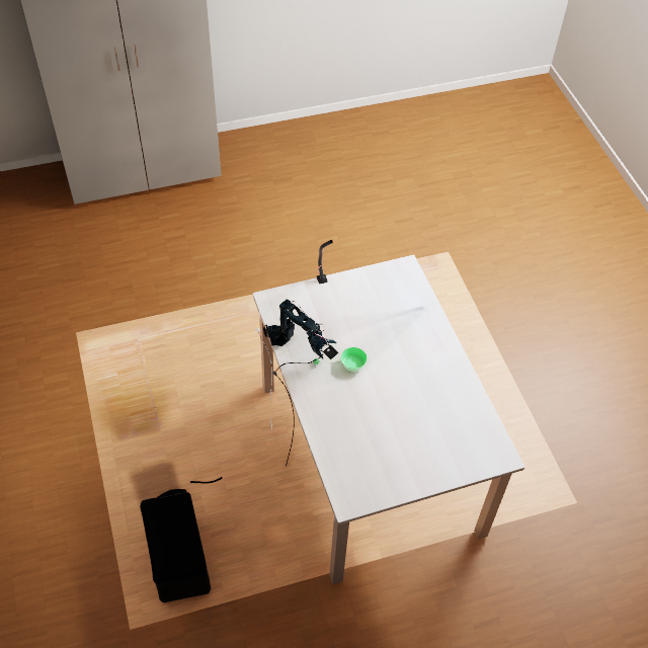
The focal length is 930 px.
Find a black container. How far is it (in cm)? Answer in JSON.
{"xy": [172, 519], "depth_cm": 406.9}
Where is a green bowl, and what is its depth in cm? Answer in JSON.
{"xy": [351, 355], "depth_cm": 405.6}
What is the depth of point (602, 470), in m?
4.574
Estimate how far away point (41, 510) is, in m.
4.363
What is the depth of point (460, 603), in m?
4.144
